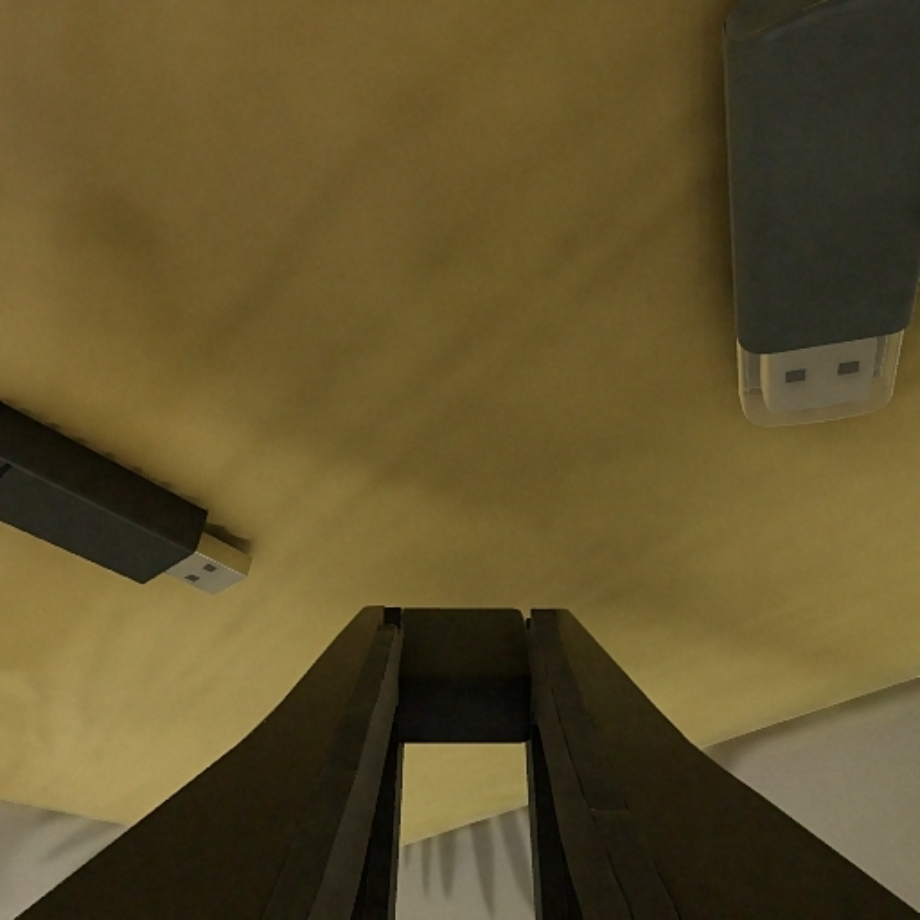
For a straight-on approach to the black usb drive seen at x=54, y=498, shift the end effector 0.065 m to the left and 0.003 m up.
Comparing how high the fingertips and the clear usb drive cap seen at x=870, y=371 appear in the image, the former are lower.
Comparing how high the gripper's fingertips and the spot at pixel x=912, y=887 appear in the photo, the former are higher.
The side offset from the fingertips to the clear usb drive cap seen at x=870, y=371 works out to 0.049 m to the right.
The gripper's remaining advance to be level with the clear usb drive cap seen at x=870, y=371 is 0.012 m.
